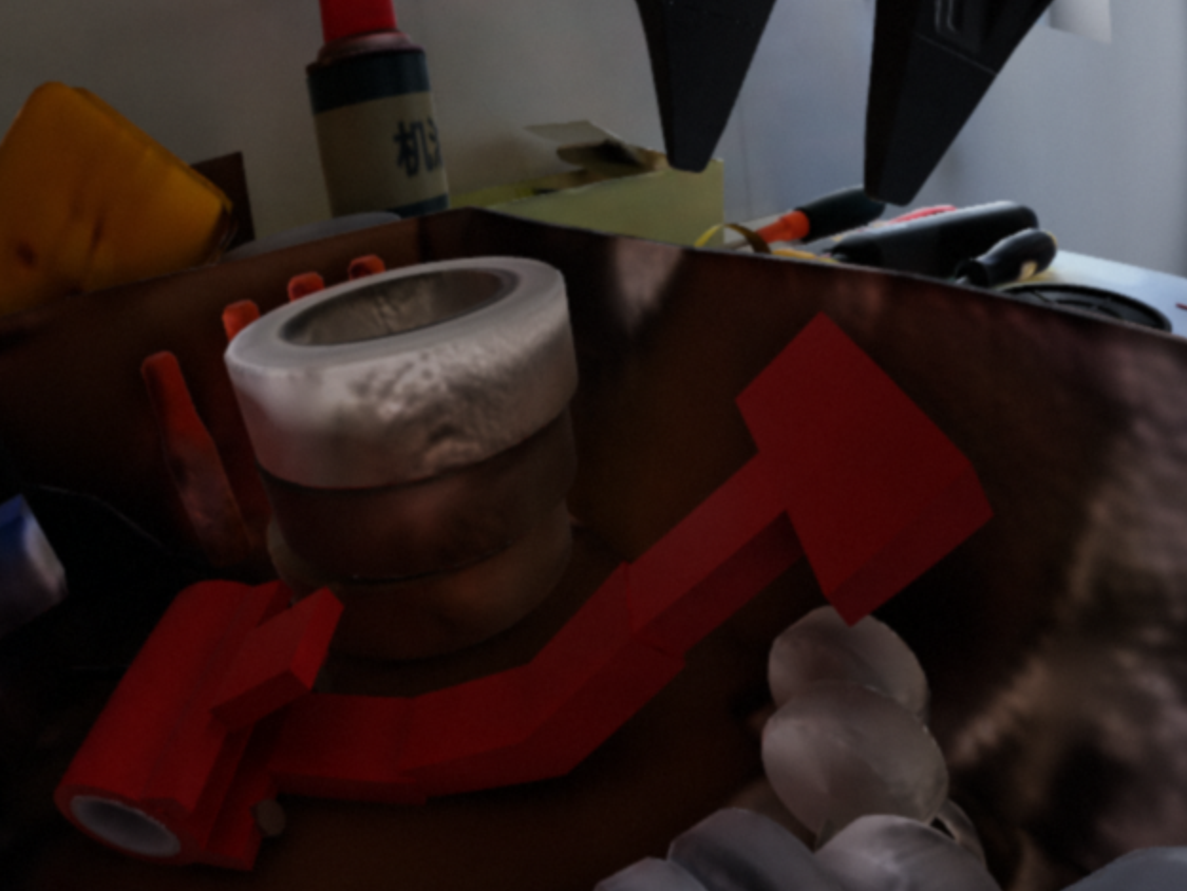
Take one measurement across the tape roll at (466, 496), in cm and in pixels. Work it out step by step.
Actual size ≈ 6.5 cm
Edges: (277, 524), (575, 476)
Size in pixels = sqrt((575 - 277)^2 + (524 - 476)^2) = 302 px
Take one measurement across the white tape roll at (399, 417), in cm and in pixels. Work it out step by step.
Actual size ≈ 6.7 cm
Edges: (243, 415), (571, 333)
Size in pixels = sqrt((571 - 243)^2 + (415 - 333)^2) = 338 px
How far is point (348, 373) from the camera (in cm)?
11.4
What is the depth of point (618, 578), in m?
0.105
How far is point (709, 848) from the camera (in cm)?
6.8
